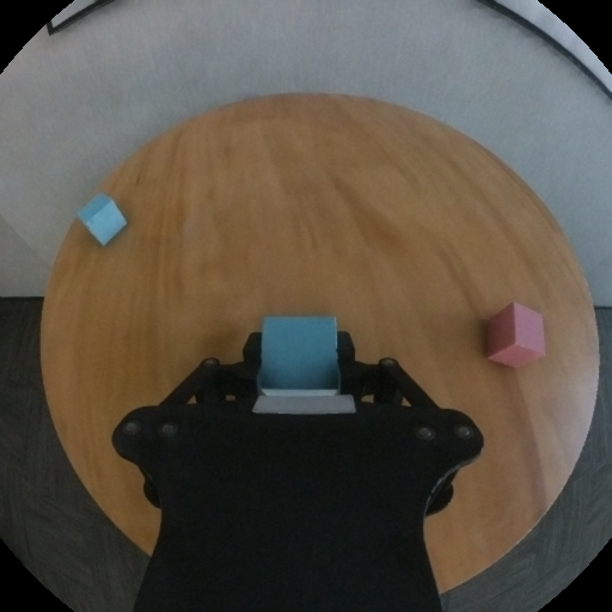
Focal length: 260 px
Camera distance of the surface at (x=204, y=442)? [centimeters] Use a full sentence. From the viewpoint of this photo, the surface at (x=204, y=442) is 5.0 centimeters away.
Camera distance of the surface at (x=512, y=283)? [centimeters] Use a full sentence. From the viewpoint of this photo, the surface at (x=512, y=283) is 17.5 centimeters away.
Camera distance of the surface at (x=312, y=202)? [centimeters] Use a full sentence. From the viewpoint of this photo, the surface at (x=312, y=202) is 20.1 centimeters away.
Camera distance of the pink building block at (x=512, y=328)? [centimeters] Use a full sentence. From the viewpoint of this photo, the pink building block at (x=512, y=328) is 12.6 centimeters away.
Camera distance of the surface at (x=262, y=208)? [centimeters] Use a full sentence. From the viewpoint of this photo, the surface at (x=262, y=208) is 19.7 centimeters away.
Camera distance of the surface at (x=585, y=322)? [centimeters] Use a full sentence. From the viewpoint of this photo, the surface at (x=585, y=322) is 16.1 centimeters away.
